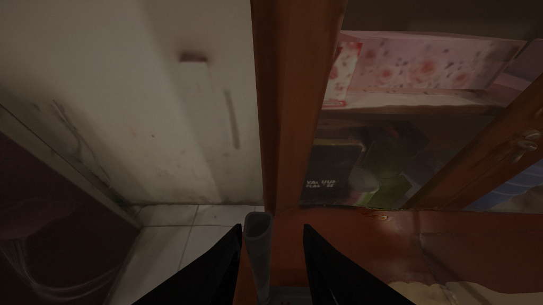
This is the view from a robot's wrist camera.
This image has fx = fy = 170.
[request] How much more forward travel do the fingers need to be level with point (285, 301), in cm? Format: JSON
[reply] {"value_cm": 7.4}
[request] What's the hand-relative offset to point (257, 289), in cm? Format: JSON Use signs: + is left and up and forward.
[reply] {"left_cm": 1.4, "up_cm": -9.1, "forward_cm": 2.6}
[request] Would a 10 centimetres advance of the TCP along its approach vector fall short of point (306, 288)? Format: JSON
[reply] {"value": false}
[request] With respect to the gripper, is point (285, 301) located on the left or on the right? Format: JSON
[reply] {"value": "right"}
[request] Lateral offset, tool tip to point (306, 288), in cm? Format: JSON Use signs: + is left.
[reply] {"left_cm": -4.5}
